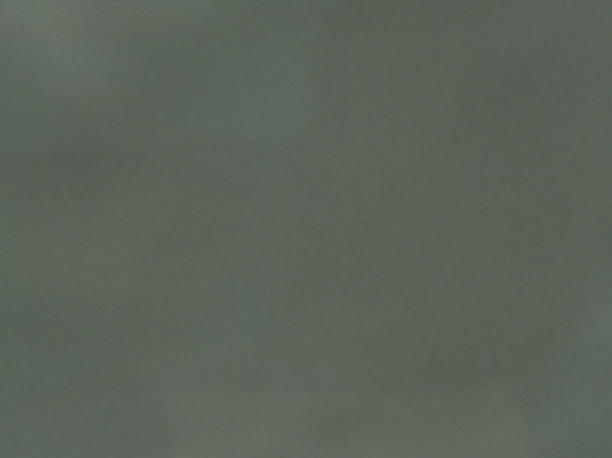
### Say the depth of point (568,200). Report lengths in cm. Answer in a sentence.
The picture puts point (568,200) at a depth of 4.9 centimeters.

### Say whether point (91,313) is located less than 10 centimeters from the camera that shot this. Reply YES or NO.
YES.

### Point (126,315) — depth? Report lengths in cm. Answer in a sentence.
The range from the camera to point (126,315) is 5.3 centimeters.

